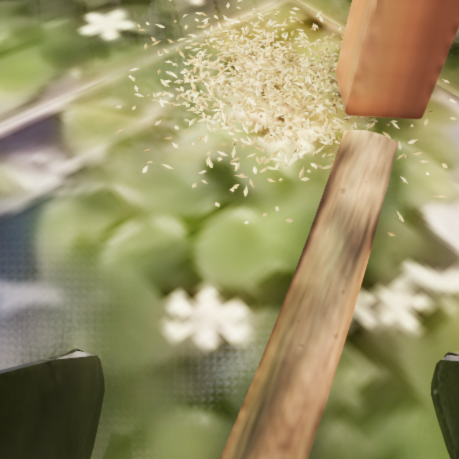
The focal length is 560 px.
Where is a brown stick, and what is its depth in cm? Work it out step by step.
Position in the image: (312, 318)
Edges: (283, 302), (348, 327)
Size in pixels = √((348 - 283)² + (327 - 302)²) = 70 px
True size ≈ 1.8 cm
Distance from the camera = focal length × true size / size in pixels = 560 × 1.8 / 70 = 14.4 cm
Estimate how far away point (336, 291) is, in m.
0.152
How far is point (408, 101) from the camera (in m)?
0.198
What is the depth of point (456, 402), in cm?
10.9
